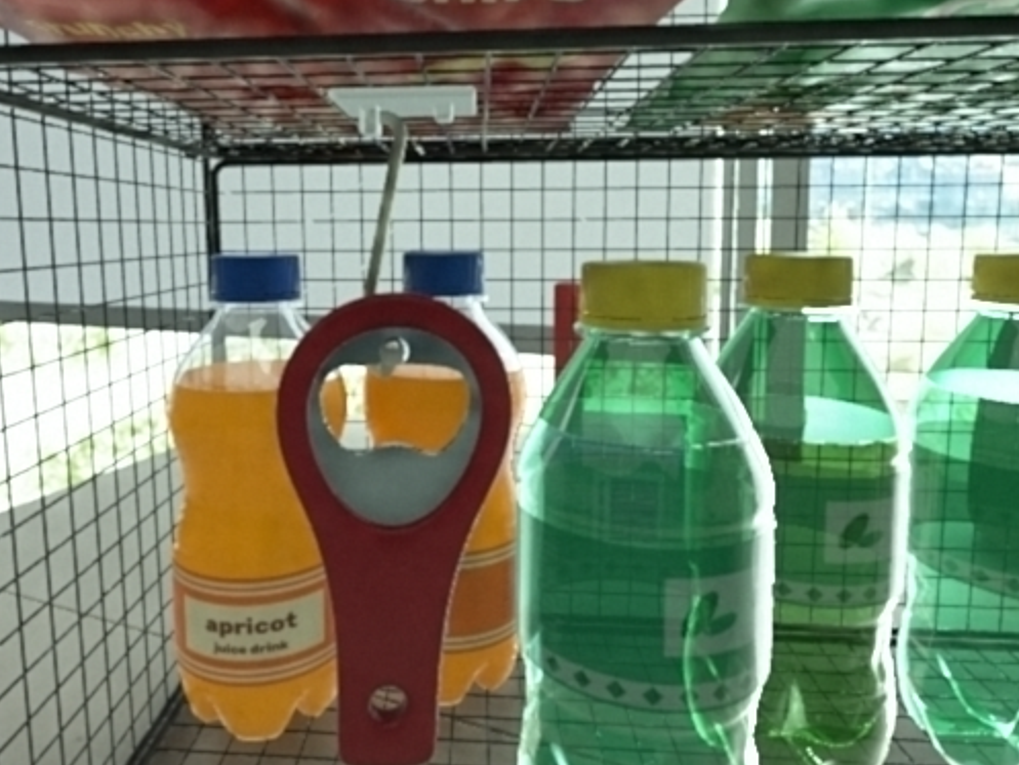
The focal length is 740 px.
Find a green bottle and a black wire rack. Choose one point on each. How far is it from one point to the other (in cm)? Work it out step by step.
Green bottle: at (620, 468), depth ≈ 16.8 cm
Black wire rack: at (550, 39), depth ≈ 12.3 cm
Offset across the image ≈ 8.5 cm
Depth offset = 16.8 - 12.3 = 4.5 cm
Straight-line distance = √(offset across the image² + depth offset²) = √(8.5² + 4.5²) = 9.6 cm
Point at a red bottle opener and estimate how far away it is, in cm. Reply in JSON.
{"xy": [409, 499], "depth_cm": 14.8}
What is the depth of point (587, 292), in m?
0.187
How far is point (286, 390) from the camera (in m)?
0.142
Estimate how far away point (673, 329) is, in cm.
17.6
